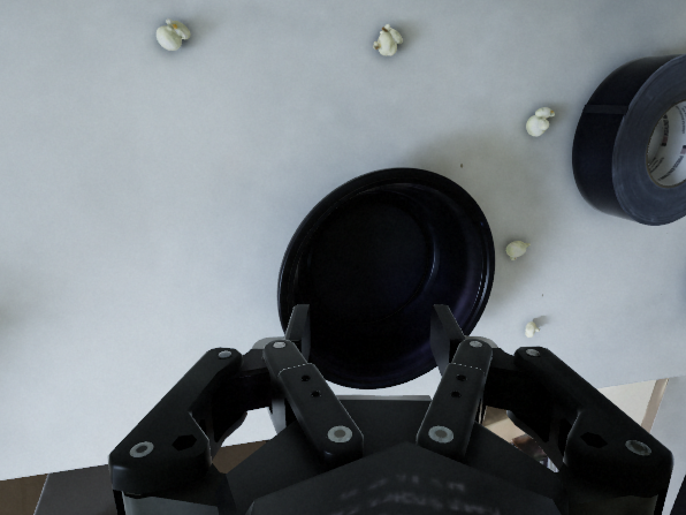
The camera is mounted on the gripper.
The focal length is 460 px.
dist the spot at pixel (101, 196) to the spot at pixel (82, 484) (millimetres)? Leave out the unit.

387

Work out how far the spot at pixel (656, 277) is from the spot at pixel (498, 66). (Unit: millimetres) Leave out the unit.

336

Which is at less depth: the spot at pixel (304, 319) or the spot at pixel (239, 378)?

spot at pixel (239, 378)

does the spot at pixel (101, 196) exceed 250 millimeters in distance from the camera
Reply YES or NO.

YES

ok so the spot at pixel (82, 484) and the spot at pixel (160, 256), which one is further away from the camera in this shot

spot at pixel (82, 484)

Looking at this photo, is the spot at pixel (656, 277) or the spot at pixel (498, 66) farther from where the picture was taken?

spot at pixel (656, 277)

